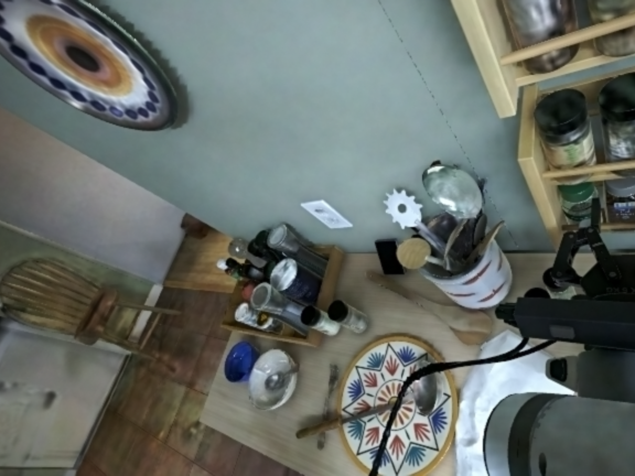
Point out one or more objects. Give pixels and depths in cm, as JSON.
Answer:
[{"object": "spice jar", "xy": [574, 147], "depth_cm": 34.3}, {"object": "crushed red pepper bottle", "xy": [614, 206], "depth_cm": 40.3}, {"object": "ladle", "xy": [466, 199], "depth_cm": 47.6}]

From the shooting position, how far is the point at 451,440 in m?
0.635

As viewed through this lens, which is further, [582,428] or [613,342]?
[613,342]

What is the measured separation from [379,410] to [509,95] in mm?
649

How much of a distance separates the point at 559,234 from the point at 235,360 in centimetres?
90.5

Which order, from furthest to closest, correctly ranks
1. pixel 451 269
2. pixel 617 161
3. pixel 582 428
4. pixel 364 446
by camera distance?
1. pixel 364 446
2. pixel 451 269
3. pixel 617 161
4. pixel 582 428

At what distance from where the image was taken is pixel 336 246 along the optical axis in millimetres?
999

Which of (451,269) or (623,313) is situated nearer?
(623,313)

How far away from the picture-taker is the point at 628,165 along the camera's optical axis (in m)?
0.328

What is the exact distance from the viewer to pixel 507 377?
0.611m

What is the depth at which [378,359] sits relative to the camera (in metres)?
0.805

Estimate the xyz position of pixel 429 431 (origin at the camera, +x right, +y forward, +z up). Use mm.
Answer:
(210, 674, -362)

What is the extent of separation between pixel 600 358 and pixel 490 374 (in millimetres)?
347

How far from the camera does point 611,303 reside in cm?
27.7

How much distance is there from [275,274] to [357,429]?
15.77 inches

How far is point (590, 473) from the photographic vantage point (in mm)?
207

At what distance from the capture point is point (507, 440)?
0.878 ft

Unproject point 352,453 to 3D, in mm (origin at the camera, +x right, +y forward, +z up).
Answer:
(72, 740, -435)
